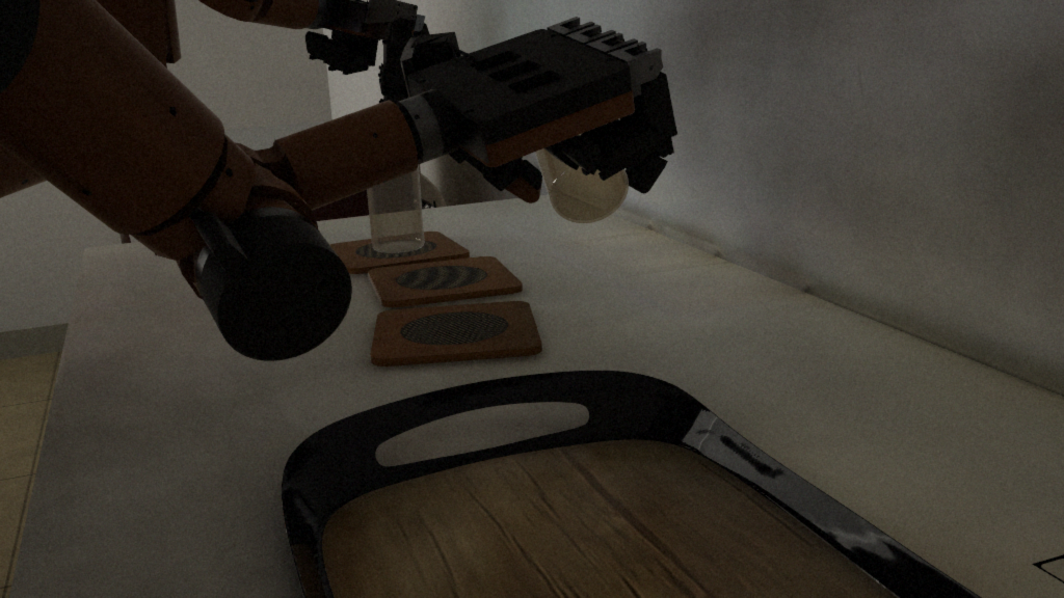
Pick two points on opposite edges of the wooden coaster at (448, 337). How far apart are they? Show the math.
Actual size ≈ 14.9 cm
Edge pixels: (373, 339), (537, 327)
Size in pixels = sqrt((537 - 373)^2 + (339 - 327)^2) = 164 px
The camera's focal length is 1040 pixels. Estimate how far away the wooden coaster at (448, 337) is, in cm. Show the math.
Depth = focal length * actual size / size in pixels = 1040 * 14.9 / 164 = 94.5 cm
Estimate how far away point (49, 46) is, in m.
0.477
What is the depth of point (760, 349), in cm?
88.6
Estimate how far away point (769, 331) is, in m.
0.930
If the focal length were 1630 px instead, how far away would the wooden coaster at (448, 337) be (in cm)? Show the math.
Depth = focal length * actual size / size in pixels = 1630 * 14.9 / 164 = 148.1 cm
